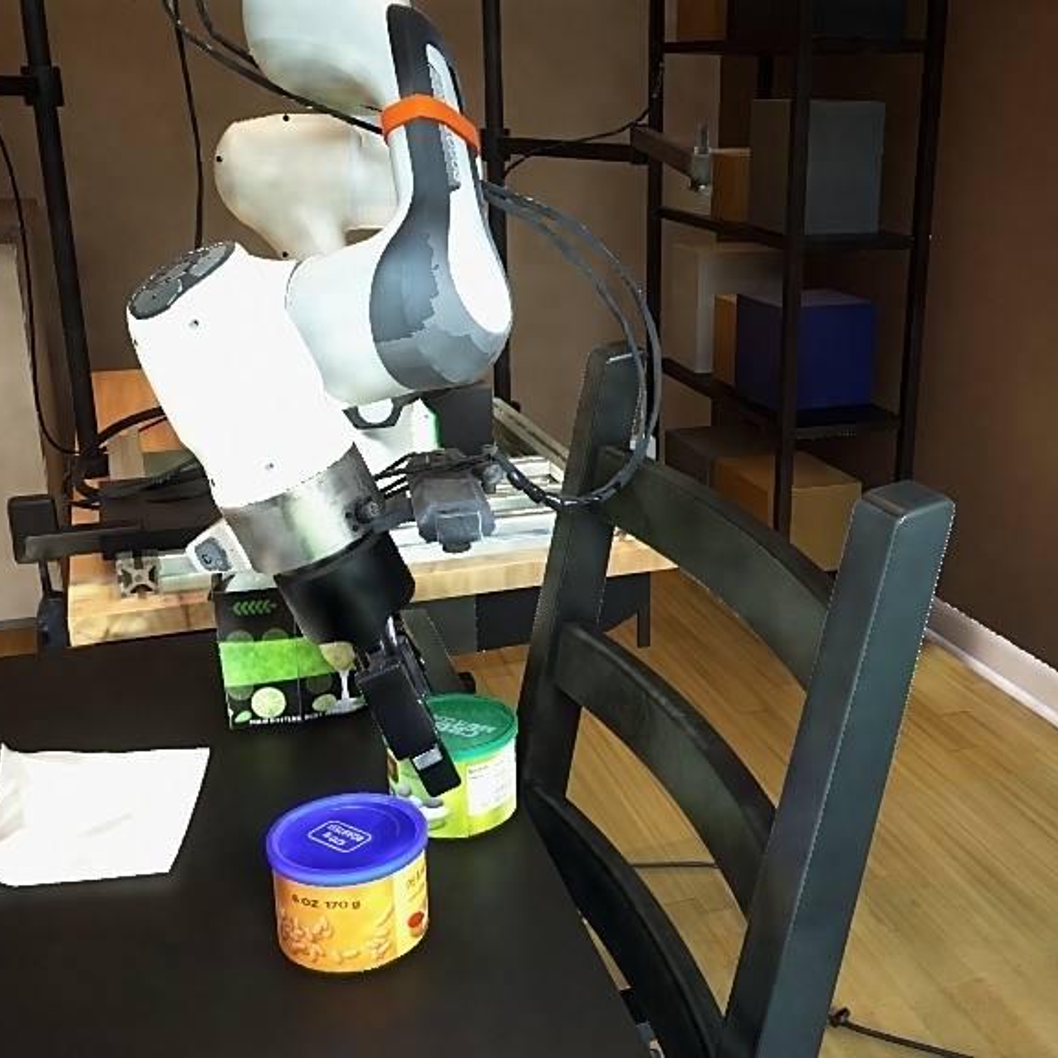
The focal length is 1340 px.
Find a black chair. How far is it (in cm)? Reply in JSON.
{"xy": [867, 649], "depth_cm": 59.0}
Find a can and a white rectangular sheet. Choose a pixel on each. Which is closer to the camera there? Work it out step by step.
Can: pixel (362, 941), depth ~ 72.1 cm
White rectangular sheet: pixel (90, 840), depth ~ 85.0 cm
Depths: 72.1 < 85.0
Closer to the camera: can
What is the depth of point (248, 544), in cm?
77.8
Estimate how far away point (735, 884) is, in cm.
70.4
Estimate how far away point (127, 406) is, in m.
2.054
